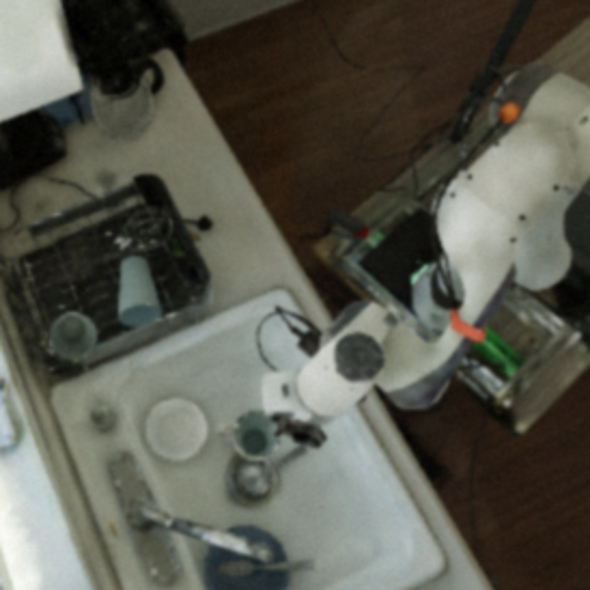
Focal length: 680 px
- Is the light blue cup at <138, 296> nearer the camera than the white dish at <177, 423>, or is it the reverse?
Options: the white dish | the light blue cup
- the light blue cup
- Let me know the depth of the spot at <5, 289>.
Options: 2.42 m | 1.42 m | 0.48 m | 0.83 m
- 1.42 m
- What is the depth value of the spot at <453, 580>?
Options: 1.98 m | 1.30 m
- 1.30 m
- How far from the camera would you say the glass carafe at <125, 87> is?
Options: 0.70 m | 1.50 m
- 1.50 m
